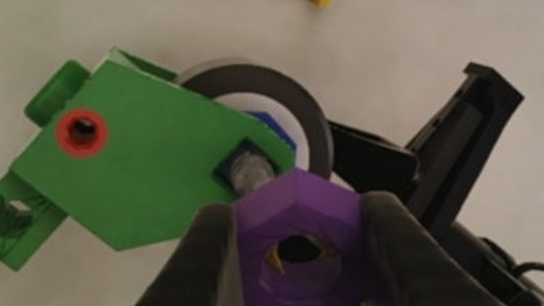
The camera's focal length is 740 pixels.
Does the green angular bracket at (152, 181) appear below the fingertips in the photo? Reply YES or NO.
NO

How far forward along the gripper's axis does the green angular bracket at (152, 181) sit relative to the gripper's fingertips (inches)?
2.8

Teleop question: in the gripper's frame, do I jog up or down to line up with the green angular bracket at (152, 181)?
down

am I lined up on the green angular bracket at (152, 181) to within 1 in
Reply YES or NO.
NO

